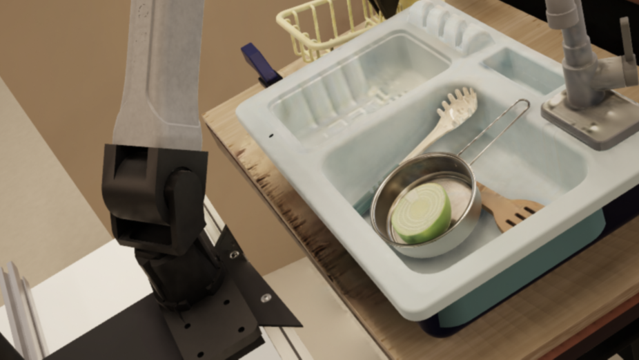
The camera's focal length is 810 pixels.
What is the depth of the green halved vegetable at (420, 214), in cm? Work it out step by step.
True size ≈ 5.3 cm
Edges: (394, 228), (449, 200)
Size in pixels = √((449 - 394)² + (228 - 200)²) = 62 px
Distance from the camera = focal length · true size / size in pixels = 810 · 5.3 / 62 = 69.2 cm
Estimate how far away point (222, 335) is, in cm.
69.3
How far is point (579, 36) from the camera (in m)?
0.641
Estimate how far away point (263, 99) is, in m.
0.891
